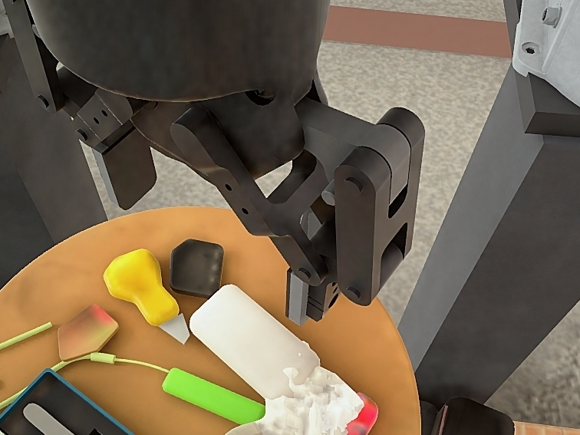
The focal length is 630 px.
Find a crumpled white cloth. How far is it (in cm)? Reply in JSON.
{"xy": [308, 403], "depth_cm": 39.2}
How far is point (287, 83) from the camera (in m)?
0.15
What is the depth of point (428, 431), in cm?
101.5
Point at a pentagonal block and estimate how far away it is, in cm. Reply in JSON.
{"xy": [77, 337], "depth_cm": 42.3}
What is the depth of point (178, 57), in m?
0.13
